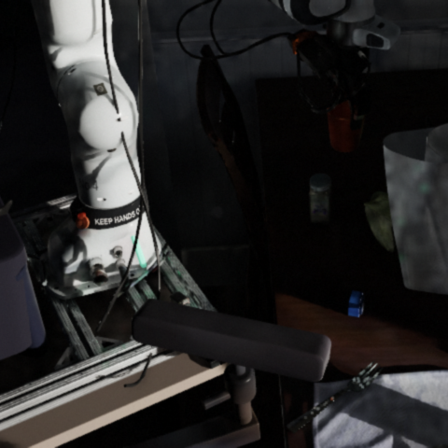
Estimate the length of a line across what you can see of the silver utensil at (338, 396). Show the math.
True size: about 17.8 cm
Edges: (291, 432), (377, 368)
Size in pixels = sqrt((377 - 291)^2 + (432 - 368)^2) = 107 px
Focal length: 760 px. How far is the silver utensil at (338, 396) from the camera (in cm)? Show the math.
Depth = focal length * true size / size in pixels = 760 * 17.8 / 107 = 126.4 cm
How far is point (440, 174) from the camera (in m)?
1.21
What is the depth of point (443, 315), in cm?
134.2
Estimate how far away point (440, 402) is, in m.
1.19
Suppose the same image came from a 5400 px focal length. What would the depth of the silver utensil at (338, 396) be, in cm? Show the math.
Depth = focal length * true size / size in pixels = 5400 * 17.8 / 107 = 898.3 cm
